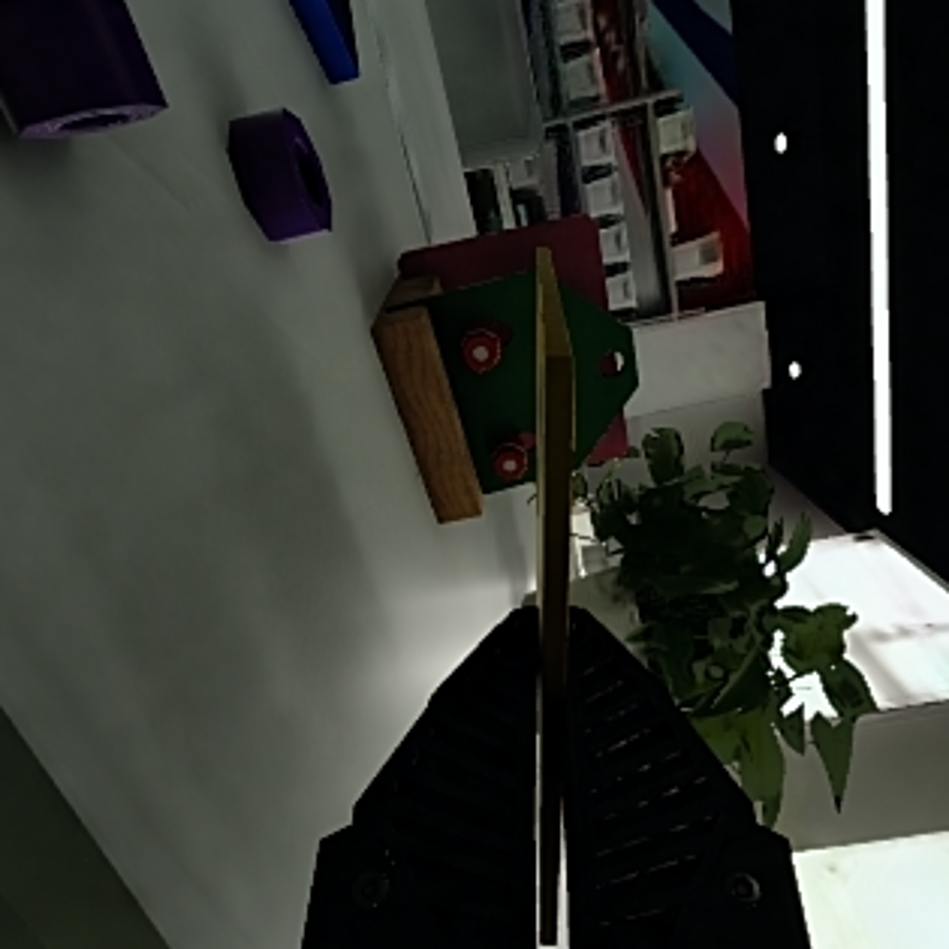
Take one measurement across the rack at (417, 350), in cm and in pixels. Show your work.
Physical span ≈ 16.4 cm
Edges: (398, 274), (448, 520)
Span in pixels = √((448 − 398)² + (520 − 274)²) = 251 px
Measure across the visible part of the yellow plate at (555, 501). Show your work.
Physical span ≈ 13.6 cm
Edges: (555, 280), (555, 945)
Span in pixels = 945 − 280 = 665 px
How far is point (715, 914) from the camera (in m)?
0.084
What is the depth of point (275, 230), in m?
0.241
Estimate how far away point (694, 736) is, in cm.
10.1
